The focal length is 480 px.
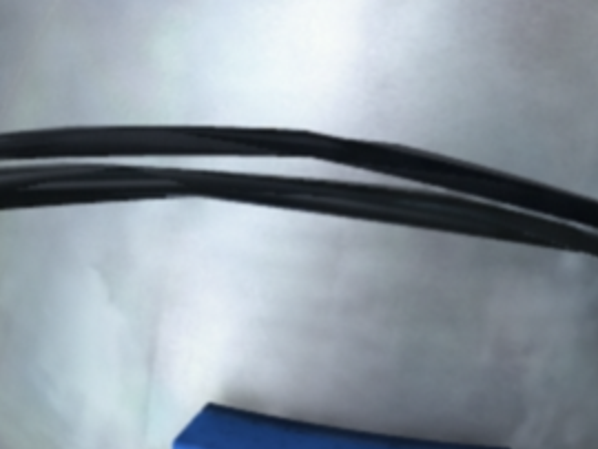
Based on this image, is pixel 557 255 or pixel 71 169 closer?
pixel 71 169

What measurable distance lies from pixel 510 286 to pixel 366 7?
63mm

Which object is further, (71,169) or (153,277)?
(153,277)

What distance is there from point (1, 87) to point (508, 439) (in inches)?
6.30

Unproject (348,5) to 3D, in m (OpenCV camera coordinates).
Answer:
(0.009, -0.044, 0.089)

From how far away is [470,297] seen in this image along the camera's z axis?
3.55 inches

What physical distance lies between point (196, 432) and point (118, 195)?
0.069 m

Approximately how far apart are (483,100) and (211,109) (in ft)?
0.184

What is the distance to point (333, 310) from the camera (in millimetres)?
98

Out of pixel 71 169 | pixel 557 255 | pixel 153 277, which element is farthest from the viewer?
pixel 153 277

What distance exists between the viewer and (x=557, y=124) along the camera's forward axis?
82mm

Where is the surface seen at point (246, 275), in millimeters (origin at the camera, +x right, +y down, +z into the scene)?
(-11, 11, 102)

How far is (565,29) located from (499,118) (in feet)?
0.078

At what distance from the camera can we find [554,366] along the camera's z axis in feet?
0.286

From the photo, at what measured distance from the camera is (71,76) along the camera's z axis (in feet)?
0.355

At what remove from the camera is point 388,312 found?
0.095m

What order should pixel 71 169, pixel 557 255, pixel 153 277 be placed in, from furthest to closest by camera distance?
1. pixel 153 277
2. pixel 557 255
3. pixel 71 169

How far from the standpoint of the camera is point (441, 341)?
0.093m

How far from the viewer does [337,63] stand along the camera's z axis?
91 mm

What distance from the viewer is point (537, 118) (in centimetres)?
8.3

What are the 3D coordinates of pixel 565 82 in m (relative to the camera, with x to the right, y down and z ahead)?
(0.051, -0.028, 0.080)

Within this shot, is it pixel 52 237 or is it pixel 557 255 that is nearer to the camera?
pixel 557 255
